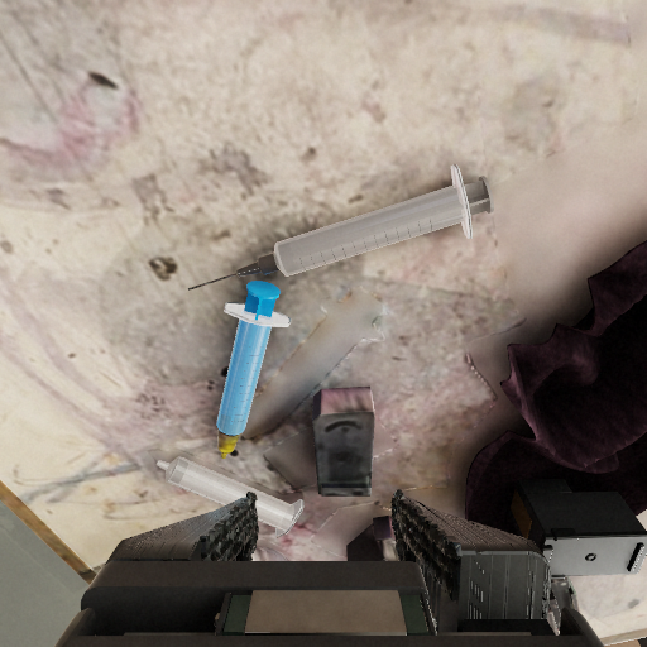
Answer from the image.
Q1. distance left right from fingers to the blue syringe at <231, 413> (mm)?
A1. left 46 millimetres

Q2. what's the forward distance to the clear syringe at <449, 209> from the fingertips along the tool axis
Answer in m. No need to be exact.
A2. around 0.02 metres

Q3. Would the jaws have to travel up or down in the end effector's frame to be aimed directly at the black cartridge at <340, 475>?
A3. down

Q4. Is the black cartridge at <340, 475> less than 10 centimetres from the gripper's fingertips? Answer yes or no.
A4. yes

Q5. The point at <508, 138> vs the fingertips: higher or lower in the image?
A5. higher

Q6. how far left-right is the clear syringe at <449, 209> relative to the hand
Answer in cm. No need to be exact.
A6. right 5 centimetres

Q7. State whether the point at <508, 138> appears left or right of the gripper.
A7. right

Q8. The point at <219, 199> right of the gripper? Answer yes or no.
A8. no

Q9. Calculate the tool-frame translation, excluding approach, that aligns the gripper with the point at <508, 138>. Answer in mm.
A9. right 71 millimetres, up 141 millimetres

